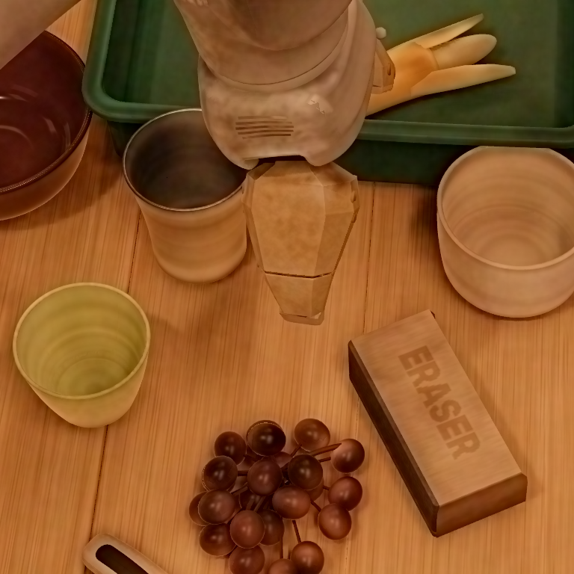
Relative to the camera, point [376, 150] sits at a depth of 1.30m.
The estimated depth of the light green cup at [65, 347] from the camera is 1.26m.
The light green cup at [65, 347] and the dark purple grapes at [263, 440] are 0.15m apart.
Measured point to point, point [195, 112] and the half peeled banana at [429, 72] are 0.18m apart.
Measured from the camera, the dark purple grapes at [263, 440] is 1.20m away.
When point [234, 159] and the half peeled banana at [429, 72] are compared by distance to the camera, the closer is point [234, 159].
